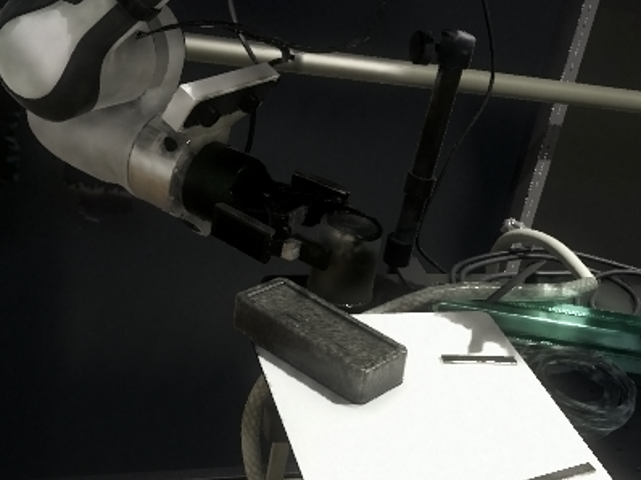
What depth does the camera see the dark grey oblong block located at 321,332 at, in cm? A rough figure will do.
=> 66cm
How long does the dark grey oblong block located at 321,332 measure from end to end, in cm? A rough figure will do.
=> 13cm
